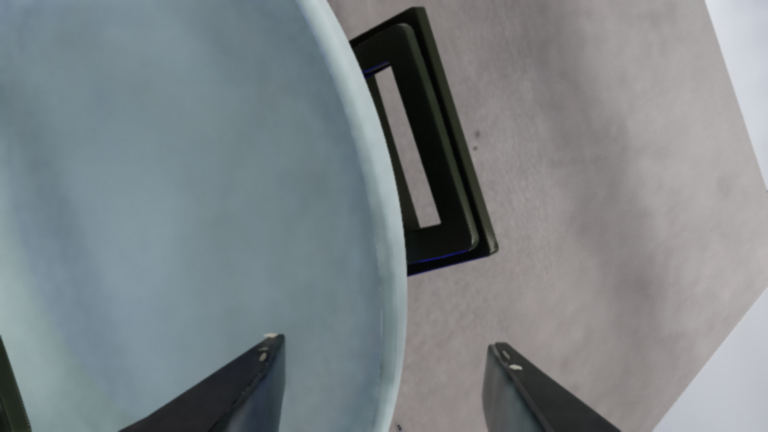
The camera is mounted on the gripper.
fingertip centering move for the spot at pixel (422,46) (meters; use signs: + is left and up): (-0.016, 0.031)
the spot at pixel (47,198) horizontal side vs hand: left
the spot at pixel (42,246) left or right of hand: left
the spot at pixel (422,46) along-axis offset from the jaw tips (meters): 0.214
